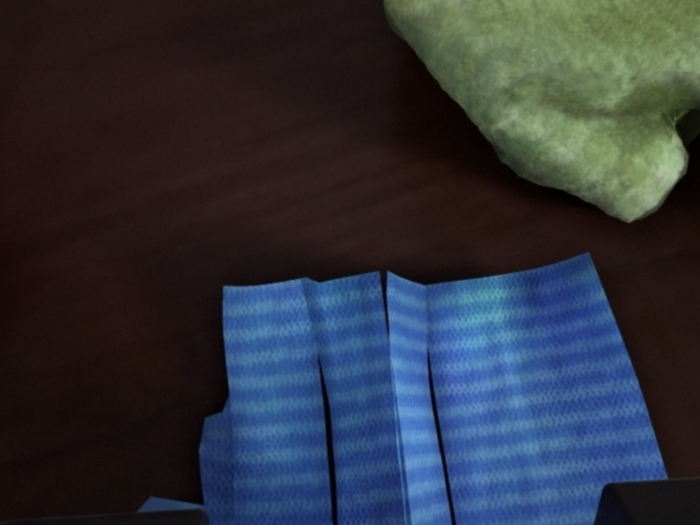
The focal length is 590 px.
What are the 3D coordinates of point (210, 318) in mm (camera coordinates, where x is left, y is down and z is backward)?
(45, 18, -190)

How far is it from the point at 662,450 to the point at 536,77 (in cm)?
11.0

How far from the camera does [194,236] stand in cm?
20.1

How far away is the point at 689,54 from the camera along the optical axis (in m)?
0.153

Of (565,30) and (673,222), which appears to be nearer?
(565,30)

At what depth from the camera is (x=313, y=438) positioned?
0.165 m

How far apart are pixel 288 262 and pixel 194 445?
6.4 cm

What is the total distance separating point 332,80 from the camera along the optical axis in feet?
0.721

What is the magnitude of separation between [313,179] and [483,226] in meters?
0.060

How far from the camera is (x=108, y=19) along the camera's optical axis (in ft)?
0.775

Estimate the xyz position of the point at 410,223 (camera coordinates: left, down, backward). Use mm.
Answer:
(-20, -13, -198)

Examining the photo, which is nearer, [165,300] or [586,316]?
[586,316]

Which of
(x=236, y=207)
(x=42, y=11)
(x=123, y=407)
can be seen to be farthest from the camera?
(x=42, y=11)

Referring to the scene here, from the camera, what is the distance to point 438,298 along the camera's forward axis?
18.1 centimetres

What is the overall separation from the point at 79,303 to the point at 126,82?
87 millimetres

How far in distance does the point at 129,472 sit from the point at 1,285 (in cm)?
7.9

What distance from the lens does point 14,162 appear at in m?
0.215

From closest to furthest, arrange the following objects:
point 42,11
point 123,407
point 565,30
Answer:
1. point 565,30
2. point 123,407
3. point 42,11

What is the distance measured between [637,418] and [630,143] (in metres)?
0.077

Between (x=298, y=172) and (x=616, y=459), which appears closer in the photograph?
(x=616, y=459)

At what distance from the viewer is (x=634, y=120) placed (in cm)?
17.1

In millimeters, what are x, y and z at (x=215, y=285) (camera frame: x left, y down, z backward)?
(44, 7, -194)

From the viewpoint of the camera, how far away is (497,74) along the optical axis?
154mm
